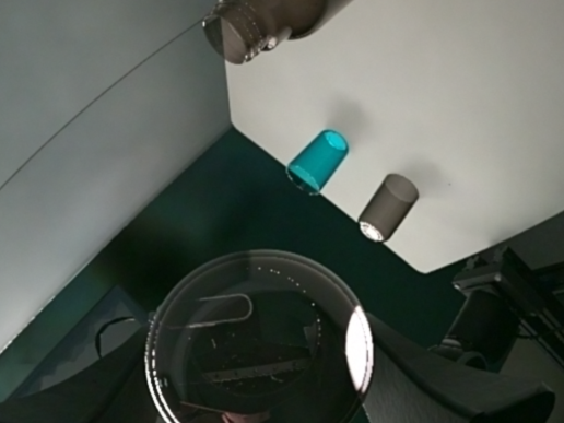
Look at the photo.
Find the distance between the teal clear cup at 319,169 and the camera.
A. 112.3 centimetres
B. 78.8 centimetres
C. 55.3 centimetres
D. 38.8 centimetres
C

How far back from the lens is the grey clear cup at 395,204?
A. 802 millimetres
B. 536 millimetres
B

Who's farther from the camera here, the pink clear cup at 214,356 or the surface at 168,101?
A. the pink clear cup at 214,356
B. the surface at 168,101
B

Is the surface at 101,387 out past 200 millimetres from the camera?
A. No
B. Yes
A

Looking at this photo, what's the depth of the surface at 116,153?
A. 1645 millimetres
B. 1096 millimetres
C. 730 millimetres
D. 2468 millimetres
C

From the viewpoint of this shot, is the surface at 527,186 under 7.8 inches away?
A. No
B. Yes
A

